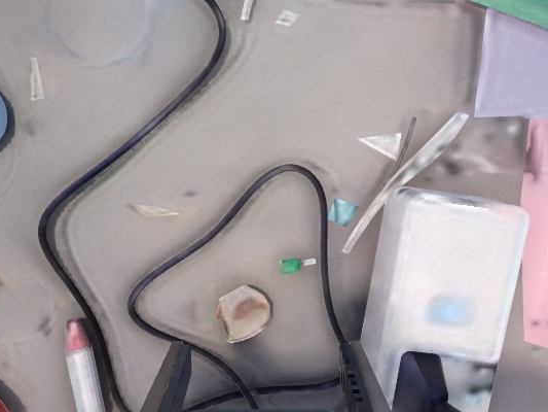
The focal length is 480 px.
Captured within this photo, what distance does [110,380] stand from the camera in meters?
0.227

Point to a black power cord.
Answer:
(207,238)

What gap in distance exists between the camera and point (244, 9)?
206 millimetres

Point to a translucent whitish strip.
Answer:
[392,182]

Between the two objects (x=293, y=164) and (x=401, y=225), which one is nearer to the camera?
(x=401, y=225)

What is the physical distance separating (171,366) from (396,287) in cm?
9.6

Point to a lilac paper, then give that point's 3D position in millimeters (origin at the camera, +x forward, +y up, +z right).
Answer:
[539, 84], at (221, 55, 121)

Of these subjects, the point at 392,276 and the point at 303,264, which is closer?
the point at 392,276

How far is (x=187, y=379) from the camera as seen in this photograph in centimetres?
16.3

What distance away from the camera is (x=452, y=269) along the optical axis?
0.654ft

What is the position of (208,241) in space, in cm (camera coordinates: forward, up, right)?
(22.1, -1.6, -3.0)

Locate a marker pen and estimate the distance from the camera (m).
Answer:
(85, 370), 0.217 m

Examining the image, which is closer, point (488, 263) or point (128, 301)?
point (488, 263)

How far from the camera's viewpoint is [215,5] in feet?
0.668

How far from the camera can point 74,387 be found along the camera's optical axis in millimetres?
218

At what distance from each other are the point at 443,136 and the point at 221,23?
109 millimetres

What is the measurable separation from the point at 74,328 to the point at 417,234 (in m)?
0.155

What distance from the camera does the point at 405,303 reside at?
200 mm

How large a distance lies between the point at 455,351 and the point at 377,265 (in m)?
0.048

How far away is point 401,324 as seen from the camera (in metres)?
0.201

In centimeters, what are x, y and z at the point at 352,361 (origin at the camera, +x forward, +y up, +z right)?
(15.9, -5.1, 2.6)

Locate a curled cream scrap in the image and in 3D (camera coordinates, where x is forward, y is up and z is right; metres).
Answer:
[250, 317], at (0.219, -0.051, -0.011)
